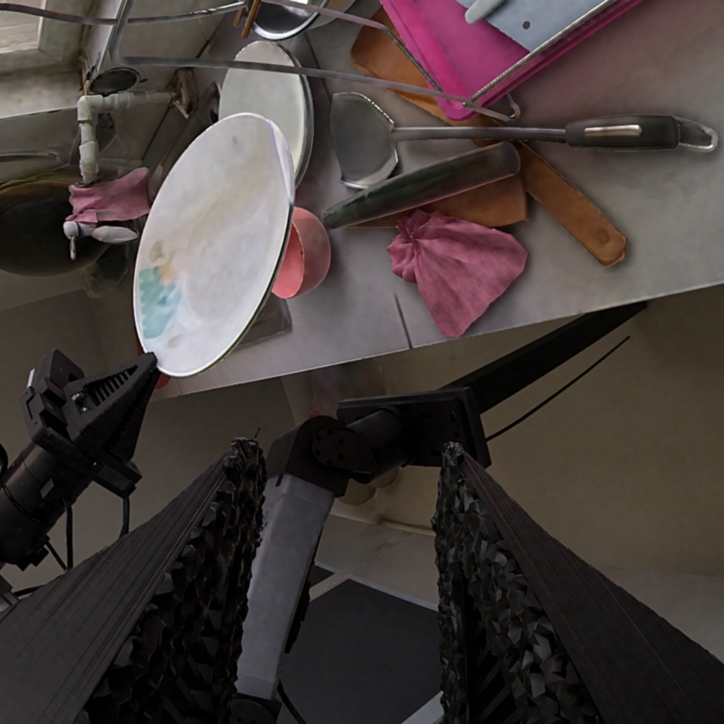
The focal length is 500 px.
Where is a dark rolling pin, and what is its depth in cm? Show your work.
Location: (374, 200)
Endpoints: (413, 169), (425, 204)
Size in the image = sqrt((425 - 413)**2 + (204 - 169)**2) = 37 px
Real size ~ 3.1 cm
Depth = focal length * real size / size in the image = 500 * 3.1 / 37 = 41.9 cm
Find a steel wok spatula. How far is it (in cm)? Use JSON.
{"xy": [357, 146], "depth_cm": 46.9}
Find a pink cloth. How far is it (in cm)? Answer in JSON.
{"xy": [463, 274], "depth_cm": 40.9}
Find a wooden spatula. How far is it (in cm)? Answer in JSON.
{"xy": [593, 224], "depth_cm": 30.6}
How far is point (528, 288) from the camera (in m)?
0.37
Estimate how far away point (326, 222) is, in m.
0.51
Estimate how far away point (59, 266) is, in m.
1.03
